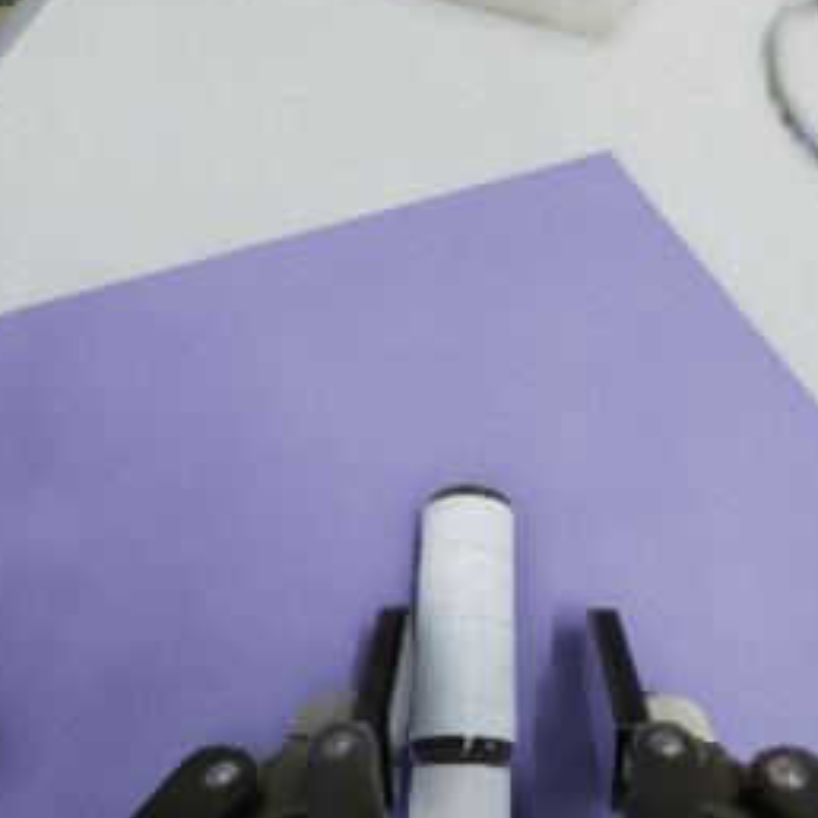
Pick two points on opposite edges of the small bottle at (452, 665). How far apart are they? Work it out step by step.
True size ≈ 2.3 cm
Endpoints: (412, 665), (513, 665)
Size in the image = 513 - 412 = 101 px
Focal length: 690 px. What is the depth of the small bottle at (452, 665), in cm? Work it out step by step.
Distance from the camera = focal length × true size / size in the image = 690 × 2.3 / 101 = 15.7 cm
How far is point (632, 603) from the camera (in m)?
0.18
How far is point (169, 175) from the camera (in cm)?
28.2
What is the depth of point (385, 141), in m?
0.30
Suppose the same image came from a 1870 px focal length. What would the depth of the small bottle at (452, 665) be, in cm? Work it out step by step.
Distance from the camera = focal length × true size / size in the image = 1870 × 2.3 / 101 = 42.6 cm
